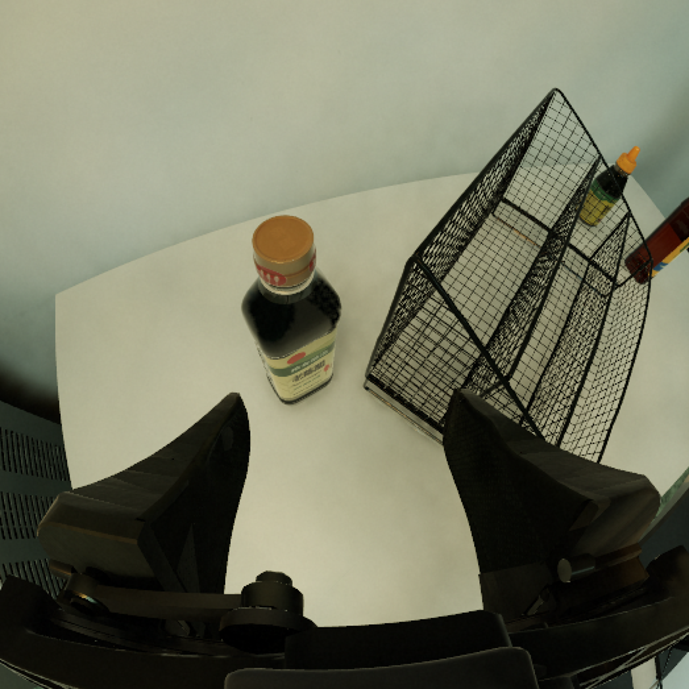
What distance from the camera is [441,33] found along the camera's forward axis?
0.310m

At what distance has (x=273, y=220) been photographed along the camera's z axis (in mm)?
187

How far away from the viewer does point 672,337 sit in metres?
0.478

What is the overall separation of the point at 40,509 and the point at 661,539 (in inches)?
36.52

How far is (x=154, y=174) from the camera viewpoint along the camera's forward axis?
0.356 m

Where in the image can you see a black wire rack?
(457, 207)

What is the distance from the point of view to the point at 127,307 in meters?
0.427

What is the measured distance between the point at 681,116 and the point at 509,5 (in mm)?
718

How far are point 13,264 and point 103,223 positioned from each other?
0.470ft

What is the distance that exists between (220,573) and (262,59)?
40.0cm

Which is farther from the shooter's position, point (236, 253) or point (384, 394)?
point (236, 253)

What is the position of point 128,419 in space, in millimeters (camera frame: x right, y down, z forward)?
(-248, 85, 373)

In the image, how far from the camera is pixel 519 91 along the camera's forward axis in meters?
0.418

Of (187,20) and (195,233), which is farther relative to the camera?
(195,233)

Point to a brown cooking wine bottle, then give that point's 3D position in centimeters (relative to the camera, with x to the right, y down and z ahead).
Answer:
[675,225], at (51.0, -18.6, 39.6)

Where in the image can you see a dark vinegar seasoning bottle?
(286, 256)

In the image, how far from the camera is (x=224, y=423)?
0.090m

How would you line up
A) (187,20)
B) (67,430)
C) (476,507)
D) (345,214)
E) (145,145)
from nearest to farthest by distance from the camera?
(476,507) < (187,20) < (145,145) < (67,430) < (345,214)

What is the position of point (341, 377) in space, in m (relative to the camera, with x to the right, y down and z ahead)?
(-0.003, 0.036, 0.412)

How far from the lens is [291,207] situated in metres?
0.503
